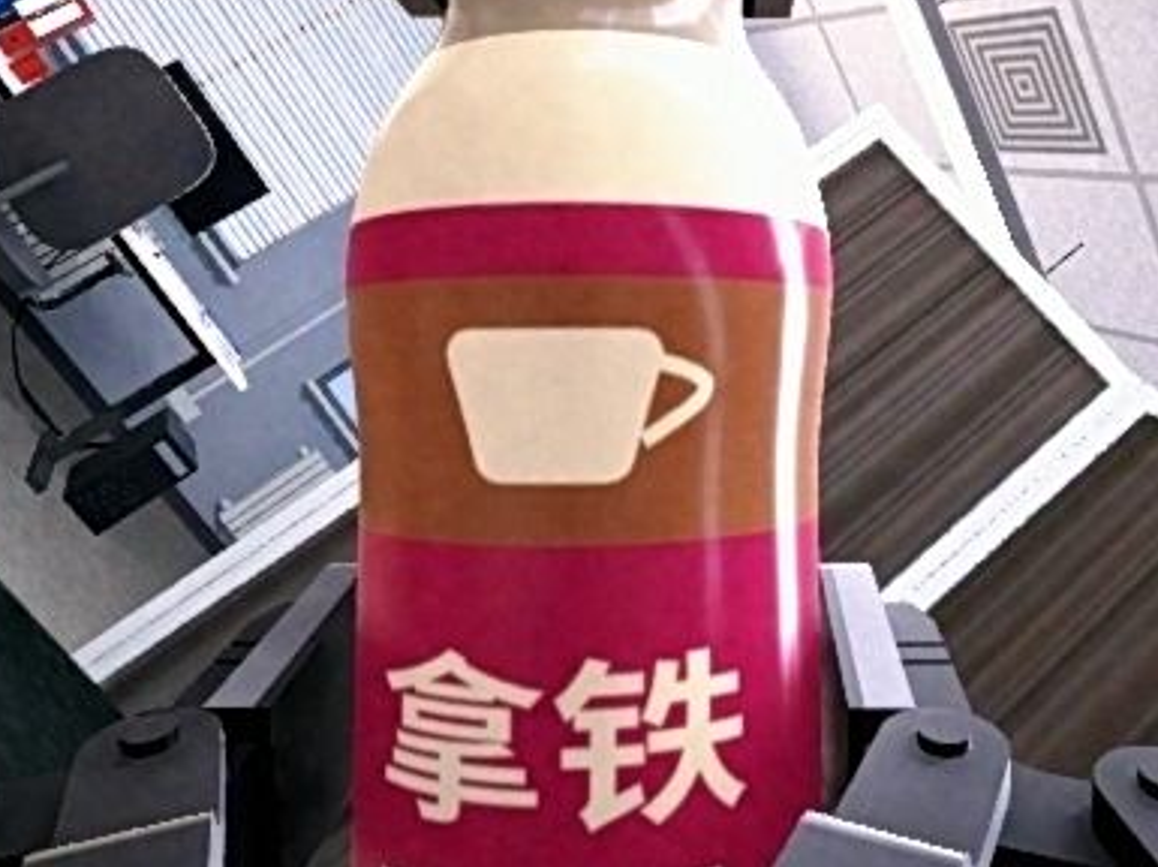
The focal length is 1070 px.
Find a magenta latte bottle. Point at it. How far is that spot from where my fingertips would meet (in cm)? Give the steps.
Where the fingertips would meet: pixel (602, 641), depth ≈ 14.1 cm
Magenta latte bottle: pixel (506, 699), depth ≈ 10.4 cm
Ahead = object depth − fingertip depth = 10.4 − 14.1 = -3.7 cm
Right of the fingertips ≈ -0.5 cm
Down from the fingertips ≈ -0.6 cm
Straight-line distance = √(ahead² + right² + down²) = √((-3.7)² + (-0.5)² + (-0.6)²) = 3.8 cm
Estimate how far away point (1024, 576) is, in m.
1.153
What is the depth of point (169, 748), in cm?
9.7
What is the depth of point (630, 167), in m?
0.107
